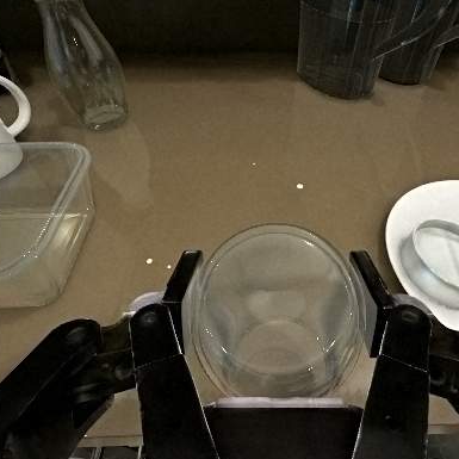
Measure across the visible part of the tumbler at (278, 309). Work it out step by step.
Real size ≈ 5.9 cm
Edge pixels: (188, 309), (365, 309)
Apparent size = 365 − 188 = 177 px
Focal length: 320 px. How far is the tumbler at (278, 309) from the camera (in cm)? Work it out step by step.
Distance from the camera = focal length × real size / apparent size = 320 × 5.9 / 177 = 10.7 cm
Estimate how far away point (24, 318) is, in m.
0.251
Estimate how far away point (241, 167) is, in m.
0.384
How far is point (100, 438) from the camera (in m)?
0.202
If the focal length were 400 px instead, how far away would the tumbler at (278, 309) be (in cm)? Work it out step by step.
Distance from the camera = focal length × real size / apparent size = 400 × 5.9 / 177 = 13.3 cm
